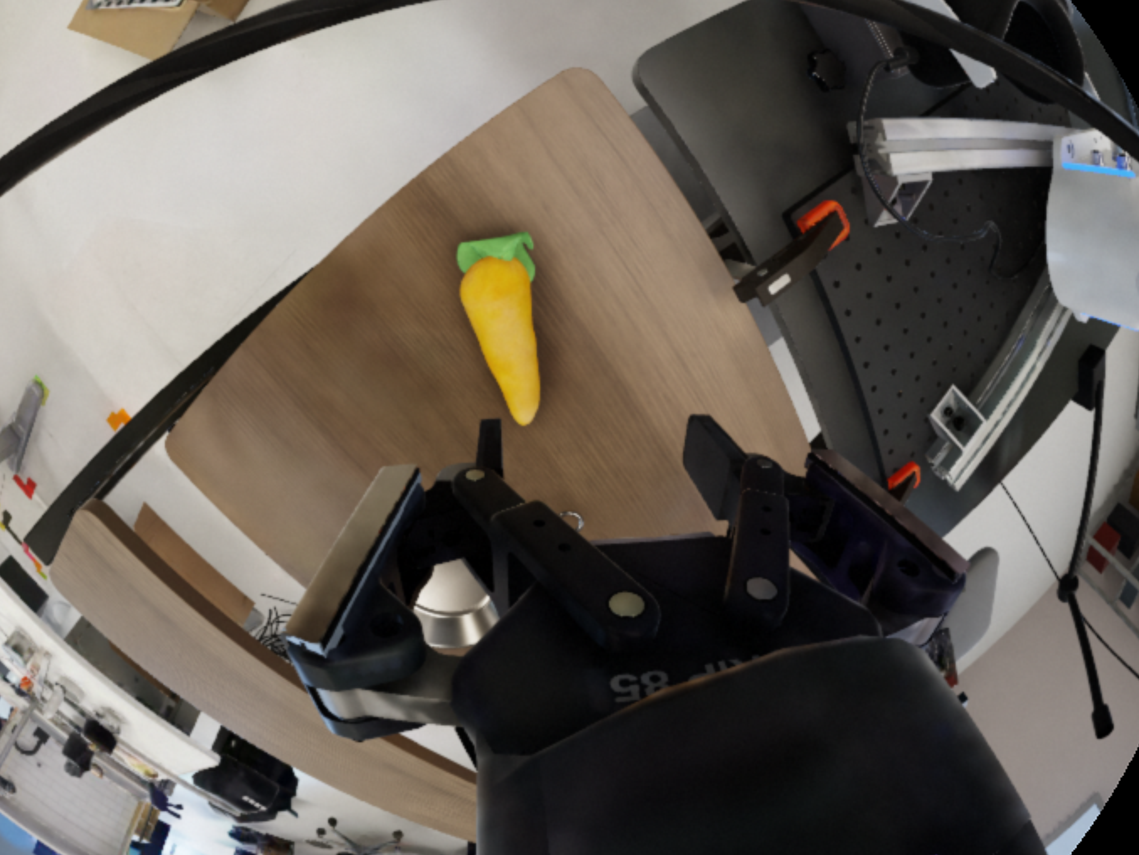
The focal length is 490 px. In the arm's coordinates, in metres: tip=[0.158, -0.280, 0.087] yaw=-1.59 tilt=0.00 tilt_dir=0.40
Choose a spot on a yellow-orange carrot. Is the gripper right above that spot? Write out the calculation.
Yellow-orange carrot: pixel (513, 337)
Spot straight below the gripper: (551, 328)
Gap right in the picture ~ -0.025 m
Gap up in the picture ~ 0.004 m
Picture right, in the arm's axes = (cos(yaw), sin(yaw)) = (cos(-1.59), sin(-1.59)) = (-0.019, -1.000)
Picture up, in the arm's axes = (-sin(yaw), cos(yaw)) = (1.000, -0.019)
Move = gap right * picture right + gap up * picture up = -0.025 * (-0.019, -1.000) + 0.004 * (1.000, -0.019) = (0.004, 0.025) m
New position = tip + move = (0.158, -0.280) + (0.004, 0.025) = (0.162, -0.255) m
Length of the move = sqrt(0.004**2 + 0.025**2) = 0.025 m
Lined up (within 0.02 m)? 0.025 >= 0.02, so no
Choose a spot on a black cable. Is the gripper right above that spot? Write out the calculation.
Black cable: pixel (904, 63)
Spot straight below the gripper: (551, 328)
Gap right in the picture ~ 0.179 m
Gap up in the picture ~ 0.183 m
Picture right, in the arm's axes = (cos(yaw), sin(yaw)) = (cos(-1.59), sin(-1.59)) = (-0.019, -1.000)
Picture up, in the arm's axes = (-sin(yaw), cos(yaw)) = (1.000, -0.019)
Move = gap right * picture right + gap up * picture up = 0.179 * (-0.019, -1.000) + 0.183 * (1.000, -0.019) = (0.180, -0.182) m
New position = tip + move = (0.158, -0.280) + (0.180, -0.182) = (0.338, -0.462) m
Length of the move = sqrt(0.180**2 + (-0.182)**2) = 0.256 m
Lined up (within 0.02 m)? 0.256 >= 0.02, so no
